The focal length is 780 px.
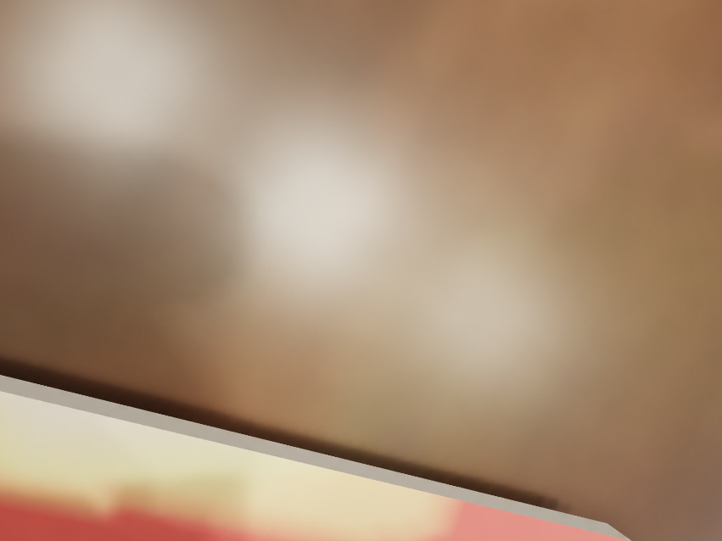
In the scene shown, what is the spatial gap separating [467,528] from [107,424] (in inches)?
3.22

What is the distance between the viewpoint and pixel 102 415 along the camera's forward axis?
0.14 m

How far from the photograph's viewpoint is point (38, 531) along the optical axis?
141mm

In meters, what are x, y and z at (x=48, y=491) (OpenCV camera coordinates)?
(-0.056, 0.040, 0.140)

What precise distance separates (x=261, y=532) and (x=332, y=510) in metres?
0.01

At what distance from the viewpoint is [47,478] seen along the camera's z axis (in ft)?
0.46

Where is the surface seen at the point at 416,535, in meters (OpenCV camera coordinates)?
(0.012, 0.057, 0.169)

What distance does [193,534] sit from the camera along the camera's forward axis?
0.15 meters

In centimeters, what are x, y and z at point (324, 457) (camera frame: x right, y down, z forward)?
(-0.8, 4.0, 16.7)

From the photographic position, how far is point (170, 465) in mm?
147

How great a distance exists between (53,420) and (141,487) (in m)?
0.02

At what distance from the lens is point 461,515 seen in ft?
0.57

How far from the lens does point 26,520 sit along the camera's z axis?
14.0 centimetres

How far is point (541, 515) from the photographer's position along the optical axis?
185 millimetres

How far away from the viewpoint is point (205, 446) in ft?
0.49

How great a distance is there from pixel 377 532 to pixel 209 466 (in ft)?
0.13

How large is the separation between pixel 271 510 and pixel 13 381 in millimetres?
55
